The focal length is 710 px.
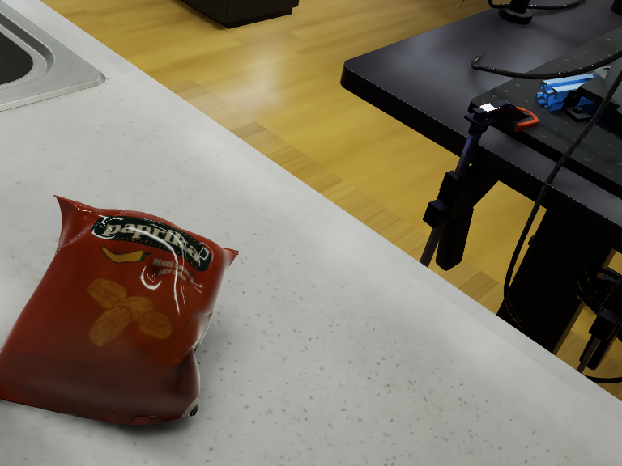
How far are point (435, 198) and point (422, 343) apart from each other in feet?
5.698

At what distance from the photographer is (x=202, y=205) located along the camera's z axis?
605 mm

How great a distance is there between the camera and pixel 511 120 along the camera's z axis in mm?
738

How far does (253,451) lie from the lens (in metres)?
0.427

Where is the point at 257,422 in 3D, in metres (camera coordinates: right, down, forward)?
(-0.034, 0.118, 0.444)

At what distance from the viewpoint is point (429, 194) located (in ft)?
7.331

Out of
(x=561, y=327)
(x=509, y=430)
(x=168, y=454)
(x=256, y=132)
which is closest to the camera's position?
(x=168, y=454)

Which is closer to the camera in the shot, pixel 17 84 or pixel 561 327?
pixel 17 84

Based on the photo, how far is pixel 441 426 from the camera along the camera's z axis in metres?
0.467

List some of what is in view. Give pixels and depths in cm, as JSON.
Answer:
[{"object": "red chip bag", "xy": [138, 299], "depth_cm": 42.8}]

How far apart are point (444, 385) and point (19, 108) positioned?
1.518ft

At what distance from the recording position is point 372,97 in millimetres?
802

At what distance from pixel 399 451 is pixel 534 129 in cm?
42.9

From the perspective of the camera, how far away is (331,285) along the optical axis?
554mm

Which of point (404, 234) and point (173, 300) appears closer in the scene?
point (173, 300)

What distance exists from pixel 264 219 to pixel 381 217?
1.510 metres

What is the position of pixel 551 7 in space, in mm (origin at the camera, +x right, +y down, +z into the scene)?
(359, -336, 1060)

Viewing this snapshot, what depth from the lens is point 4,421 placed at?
0.413m
